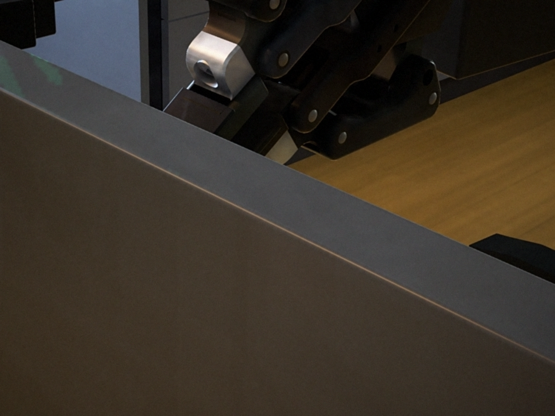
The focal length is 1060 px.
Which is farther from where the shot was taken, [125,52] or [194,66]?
[125,52]

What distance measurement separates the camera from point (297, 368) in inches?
8.75

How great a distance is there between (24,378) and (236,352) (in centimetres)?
10.6

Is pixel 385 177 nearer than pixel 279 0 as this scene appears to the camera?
No

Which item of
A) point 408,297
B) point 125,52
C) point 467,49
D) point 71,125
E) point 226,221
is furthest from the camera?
point 125,52

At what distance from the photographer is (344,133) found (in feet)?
1.10

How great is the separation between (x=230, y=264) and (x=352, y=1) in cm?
11.4

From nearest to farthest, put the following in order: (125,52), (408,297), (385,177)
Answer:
(408,297), (125,52), (385,177)

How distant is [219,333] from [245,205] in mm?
34

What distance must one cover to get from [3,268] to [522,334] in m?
0.17

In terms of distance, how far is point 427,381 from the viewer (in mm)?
196

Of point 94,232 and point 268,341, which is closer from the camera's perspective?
point 268,341

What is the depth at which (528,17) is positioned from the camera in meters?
0.95

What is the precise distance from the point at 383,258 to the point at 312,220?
0.77 inches

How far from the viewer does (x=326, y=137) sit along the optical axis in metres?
0.33

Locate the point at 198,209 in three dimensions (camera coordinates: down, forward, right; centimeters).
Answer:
(0.0, 23.0, -1.7)

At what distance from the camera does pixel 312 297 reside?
0.21 meters

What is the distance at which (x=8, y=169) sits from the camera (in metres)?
0.28

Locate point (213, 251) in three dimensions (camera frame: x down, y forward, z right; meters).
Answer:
(0.010, 0.231, -0.014)

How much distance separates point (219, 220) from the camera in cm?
22.6

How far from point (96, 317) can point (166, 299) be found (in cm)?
3.4

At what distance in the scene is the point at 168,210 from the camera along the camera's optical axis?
0.24 metres

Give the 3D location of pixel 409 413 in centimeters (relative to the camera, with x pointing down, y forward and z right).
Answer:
(3.9, 20.2, 2.5)
